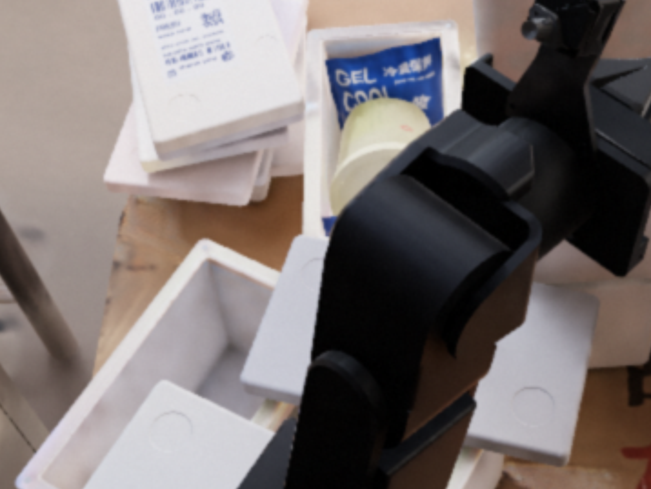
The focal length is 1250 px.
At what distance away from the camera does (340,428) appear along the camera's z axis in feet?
1.776

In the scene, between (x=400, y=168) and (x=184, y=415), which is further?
(x=184, y=415)

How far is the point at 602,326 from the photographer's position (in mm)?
1070

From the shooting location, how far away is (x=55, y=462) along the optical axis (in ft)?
3.202

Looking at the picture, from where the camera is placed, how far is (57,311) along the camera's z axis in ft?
6.600

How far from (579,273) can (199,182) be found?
39.0 cm

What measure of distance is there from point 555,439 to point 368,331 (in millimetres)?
448

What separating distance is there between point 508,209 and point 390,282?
2.24 inches

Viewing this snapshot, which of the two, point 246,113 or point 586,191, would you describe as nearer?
point 586,191

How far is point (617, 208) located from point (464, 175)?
7.1 cm

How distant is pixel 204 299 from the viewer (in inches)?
43.15

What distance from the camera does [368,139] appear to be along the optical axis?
1151 mm

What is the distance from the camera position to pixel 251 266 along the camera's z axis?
1.057 meters

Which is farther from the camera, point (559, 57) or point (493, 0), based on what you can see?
point (493, 0)

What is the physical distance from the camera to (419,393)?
1.687ft

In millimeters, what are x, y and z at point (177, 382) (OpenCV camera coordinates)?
(-130, 121, 1113)

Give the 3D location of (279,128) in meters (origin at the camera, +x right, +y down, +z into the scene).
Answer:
(-0.044, -0.112, 1.198)
